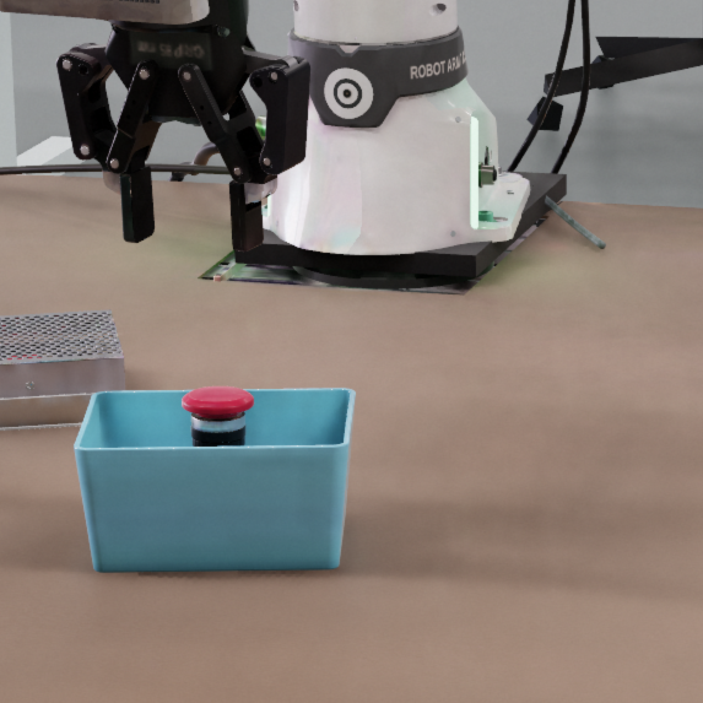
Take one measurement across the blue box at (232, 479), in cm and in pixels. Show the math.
Physical size ≈ 14.0 cm
Edges: (79, 482), (348, 478)
Apparent size = √((348 - 79)² + (482 - 478)²) = 269 px
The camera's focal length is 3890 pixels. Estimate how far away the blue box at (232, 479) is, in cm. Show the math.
Distance from the camera = focal length · physical size / apparent size = 3890 · 14.0 / 269 = 202.5 cm
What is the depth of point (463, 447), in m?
2.25
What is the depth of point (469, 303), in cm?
255.6
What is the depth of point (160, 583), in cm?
202.6
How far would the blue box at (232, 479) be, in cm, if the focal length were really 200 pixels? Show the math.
Distance from the camera = focal length · physical size / apparent size = 200 · 14.0 / 269 = 10.4 cm
